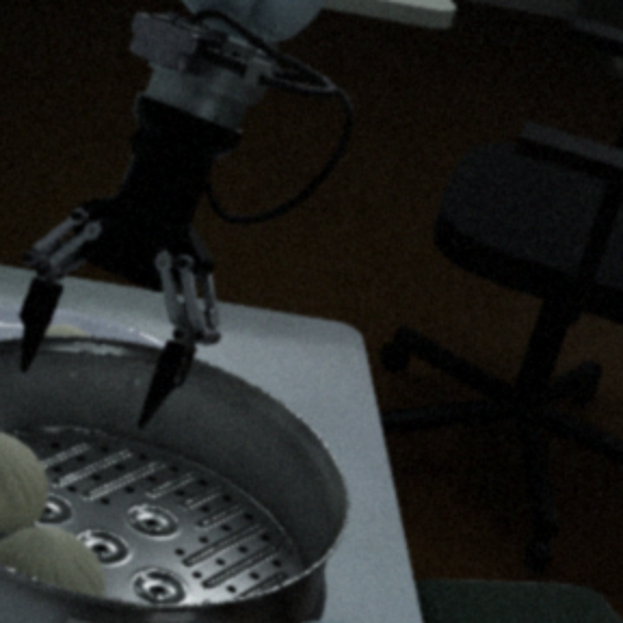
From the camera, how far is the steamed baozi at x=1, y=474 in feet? Approx. 4 feet
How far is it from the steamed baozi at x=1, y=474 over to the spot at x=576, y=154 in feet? Approx. 5 feet
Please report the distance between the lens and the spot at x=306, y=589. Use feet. Approx. 4 feet
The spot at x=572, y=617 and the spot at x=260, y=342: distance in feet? Approx. 3 feet
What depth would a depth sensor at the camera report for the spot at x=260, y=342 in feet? Approx. 6 feet
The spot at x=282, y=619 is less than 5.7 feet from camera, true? Yes
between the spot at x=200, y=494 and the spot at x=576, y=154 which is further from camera The spot at x=576, y=154
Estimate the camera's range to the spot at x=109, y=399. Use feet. Approx. 4 feet
